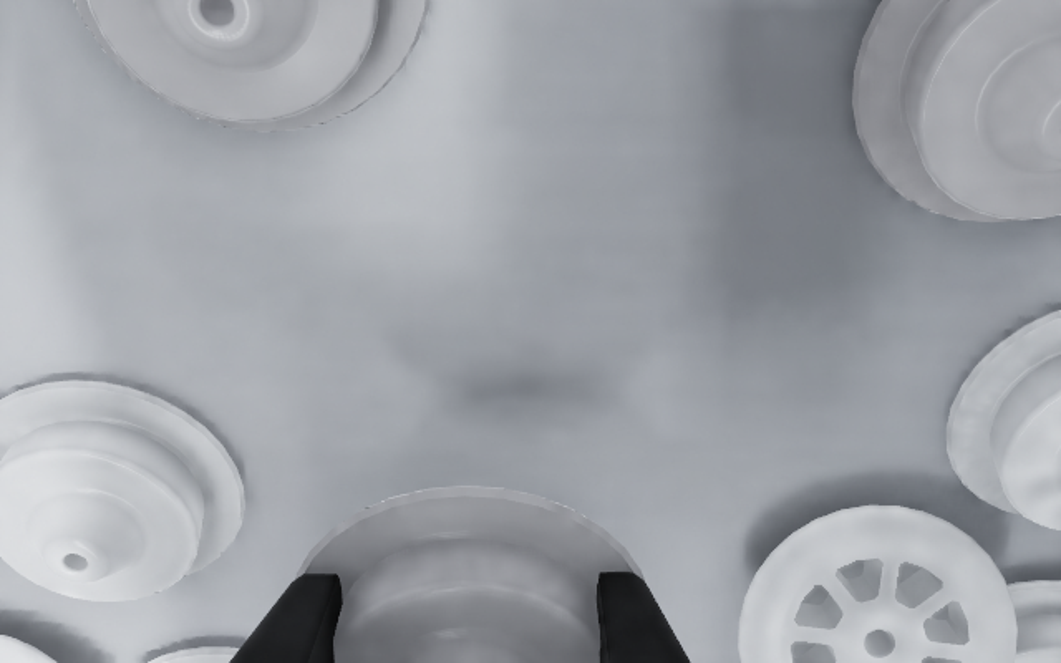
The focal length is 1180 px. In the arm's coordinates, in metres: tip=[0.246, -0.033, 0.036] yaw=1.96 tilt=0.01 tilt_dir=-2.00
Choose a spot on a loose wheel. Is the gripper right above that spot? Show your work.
Loose wheel: at (108, 529)
Spot straight below the gripper: (484, 396)
Gap right in the image ≈ -0.036 m
Gap up in the image ≈ -0.008 m
Image right, in the arm's axes = (cos(yaw), sin(yaw)) = (cos(1.96), sin(1.96)) = (-0.379, 0.925)
Image up, in the arm's axes = (-sin(yaw), cos(yaw)) = (-0.925, -0.379)
Move = gap right × image right + gap up × image up = -0.036 × (-0.379, 0.925) + (-0.008) × (-0.925, -0.379) = (0.021, -0.030) m
New position = tip + move = (0.246, -0.033) + (0.021, -0.030) = (0.267, -0.063) m
Length of the move = √(0.021² + (-0.030)²) = 0.037 m
Lined up (within 0.02 m)? 0.037 ≥ 0.02, so no
